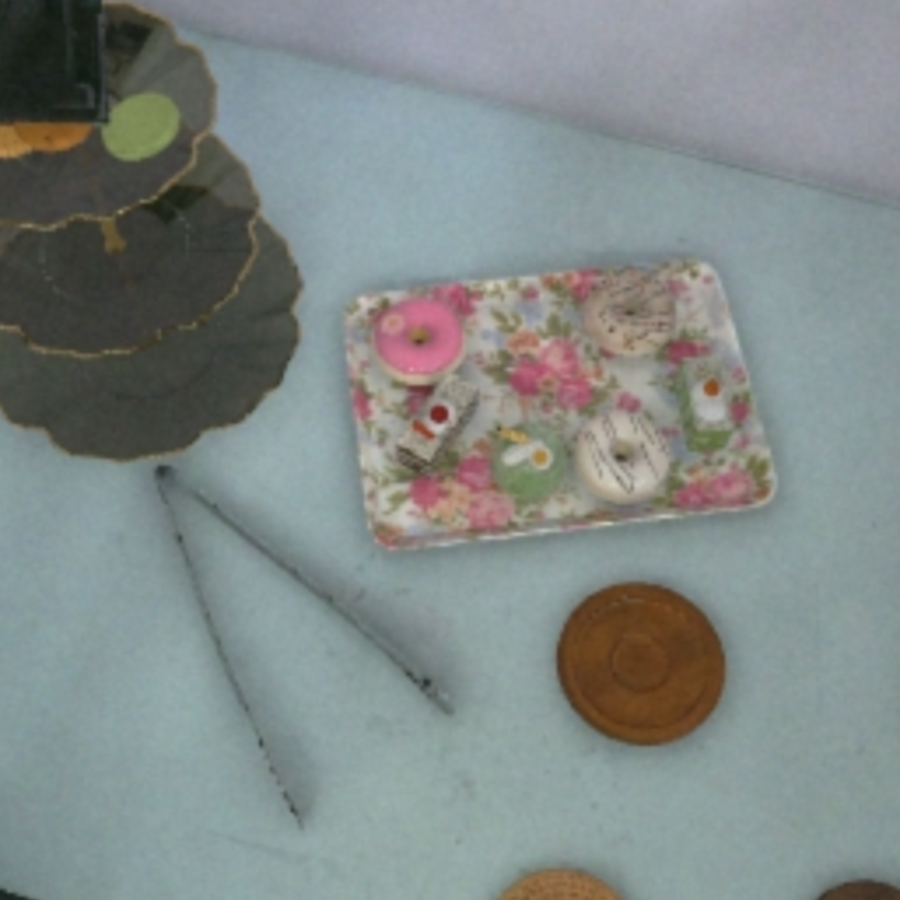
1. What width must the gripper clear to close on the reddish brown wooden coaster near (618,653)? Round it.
The reddish brown wooden coaster near (618,653) is roughly 11 cm across.
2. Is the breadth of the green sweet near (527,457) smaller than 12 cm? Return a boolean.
True
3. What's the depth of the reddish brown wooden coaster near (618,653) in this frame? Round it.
The distance between the lens and the reddish brown wooden coaster near (618,653) is 82 cm.
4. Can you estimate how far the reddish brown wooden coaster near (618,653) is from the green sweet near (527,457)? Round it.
The distance separating the green sweet near (527,457) and the reddish brown wooden coaster near (618,653) is roughly 15 cm.
